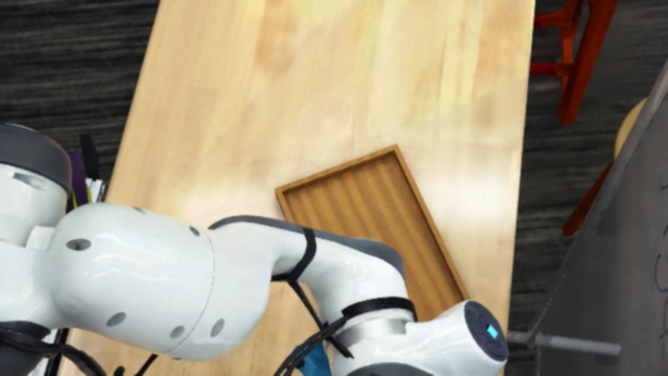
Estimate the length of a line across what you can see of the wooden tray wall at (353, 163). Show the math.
Real size ≈ 17.7 cm
Edge pixels: (279, 191), (394, 149)
Size in the image = √((394 - 279)² + (191 - 149)²) = 122 px
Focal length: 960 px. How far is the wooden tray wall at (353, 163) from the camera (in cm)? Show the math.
Depth = focal length · real size / size in the image = 960 · 17.7 / 122 = 139.3 cm
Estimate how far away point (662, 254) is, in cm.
109.5
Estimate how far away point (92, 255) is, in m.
0.710
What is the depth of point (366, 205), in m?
1.380
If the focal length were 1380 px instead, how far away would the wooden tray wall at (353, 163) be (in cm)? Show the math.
Depth = focal length · real size / size in the image = 1380 · 17.7 / 122 = 200.2 cm
